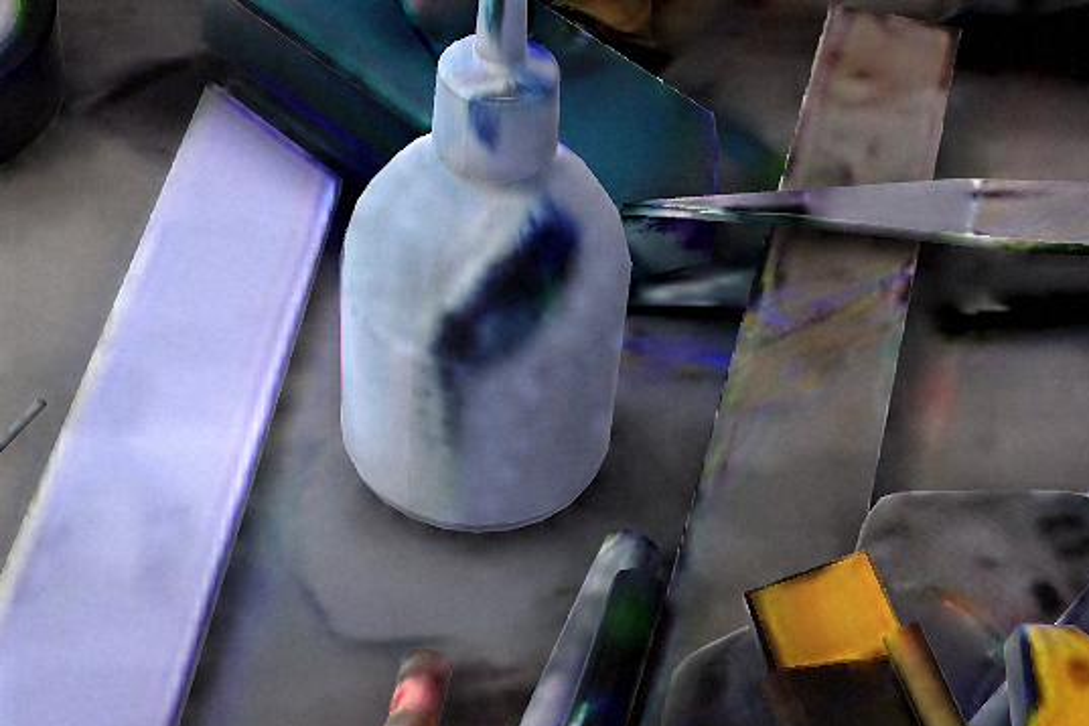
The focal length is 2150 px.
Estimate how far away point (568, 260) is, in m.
0.304
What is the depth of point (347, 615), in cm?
32.1
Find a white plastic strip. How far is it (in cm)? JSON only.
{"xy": [169, 345], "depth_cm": 35.1}
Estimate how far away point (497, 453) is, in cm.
31.9
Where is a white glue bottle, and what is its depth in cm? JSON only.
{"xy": [485, 207], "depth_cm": 29.9}
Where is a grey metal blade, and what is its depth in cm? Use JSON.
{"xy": [1045, 209], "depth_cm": 37.5}
